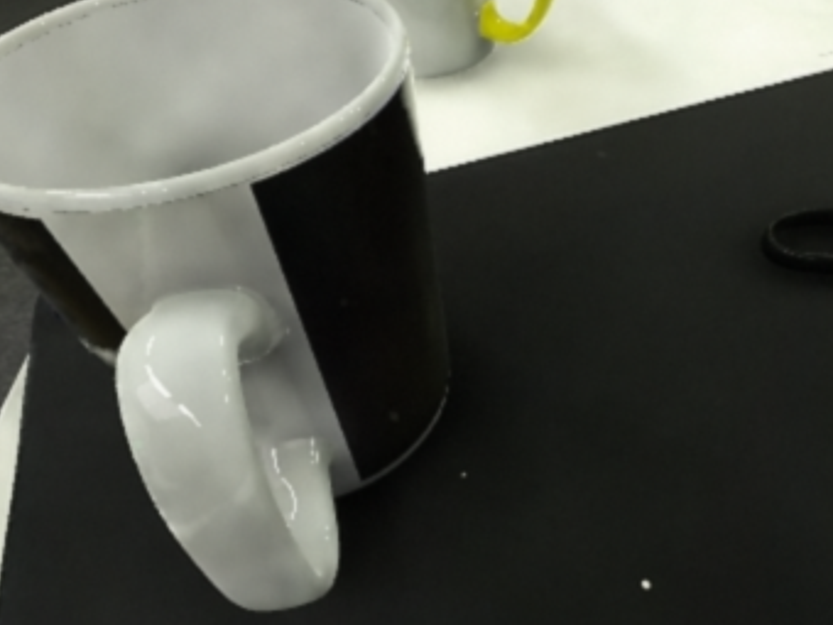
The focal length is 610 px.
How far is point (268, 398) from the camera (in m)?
0.128
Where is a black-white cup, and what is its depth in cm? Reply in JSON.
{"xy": [184, 116], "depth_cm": 16.0}
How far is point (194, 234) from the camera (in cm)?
9.5
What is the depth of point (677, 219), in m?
0.235
